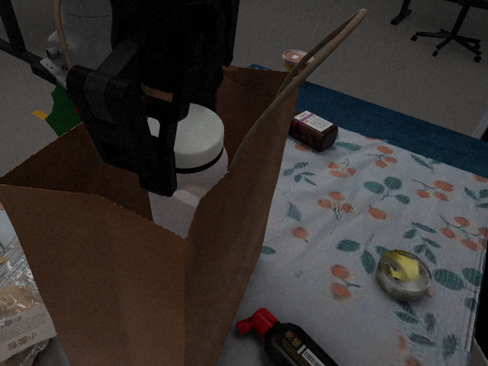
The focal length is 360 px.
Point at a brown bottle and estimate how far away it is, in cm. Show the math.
Pixel: (322, 129)
Edge pixels: (305, 145), (319, 116)
Size in pixels = √((319 − 305)² + (145 − 116)²) = 32 px
Actual size ≈ 6.2 cm
Depth = focal length × actual size ÷ size in pixels = 360 × 6.2 ÷ 32 = 69.8 cm
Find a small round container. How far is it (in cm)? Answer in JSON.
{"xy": [409, 286], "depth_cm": 42.6}
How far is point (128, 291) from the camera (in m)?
0.212
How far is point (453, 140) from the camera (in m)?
0.738
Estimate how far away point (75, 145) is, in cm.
22.0
